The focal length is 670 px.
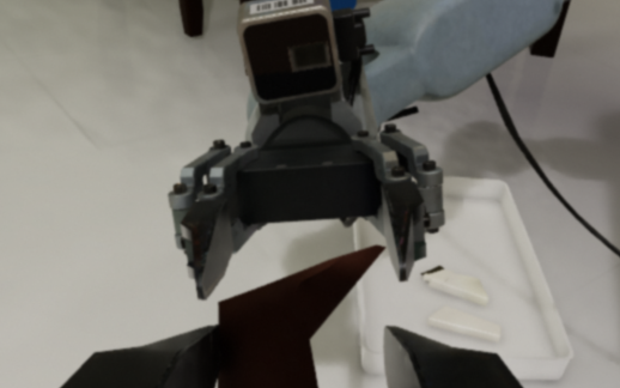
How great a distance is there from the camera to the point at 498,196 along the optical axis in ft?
3.766

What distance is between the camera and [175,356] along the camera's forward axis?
89mm

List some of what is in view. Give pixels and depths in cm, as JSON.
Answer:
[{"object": "dark brown angular slab", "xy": [271, 323], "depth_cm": 11.9}]

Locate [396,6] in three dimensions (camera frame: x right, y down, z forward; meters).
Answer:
(0.065, -0.140, 0.498)

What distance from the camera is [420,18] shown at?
1.531 feet

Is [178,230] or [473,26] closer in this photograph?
[178,230]

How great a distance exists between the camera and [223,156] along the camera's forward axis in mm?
297

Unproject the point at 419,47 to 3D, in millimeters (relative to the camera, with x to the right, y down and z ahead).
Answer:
(76, -102, 465)

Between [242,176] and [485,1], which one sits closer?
[242,176]

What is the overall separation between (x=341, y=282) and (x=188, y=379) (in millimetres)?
34

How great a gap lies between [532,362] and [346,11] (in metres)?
0.646

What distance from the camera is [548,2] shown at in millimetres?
515

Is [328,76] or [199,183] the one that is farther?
[328,76]

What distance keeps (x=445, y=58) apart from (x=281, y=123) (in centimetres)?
19.8

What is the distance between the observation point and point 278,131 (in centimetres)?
32.0

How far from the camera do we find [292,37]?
0.954 ft

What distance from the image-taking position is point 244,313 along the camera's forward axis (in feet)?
0.388

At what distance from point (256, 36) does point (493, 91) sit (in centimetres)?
36.3
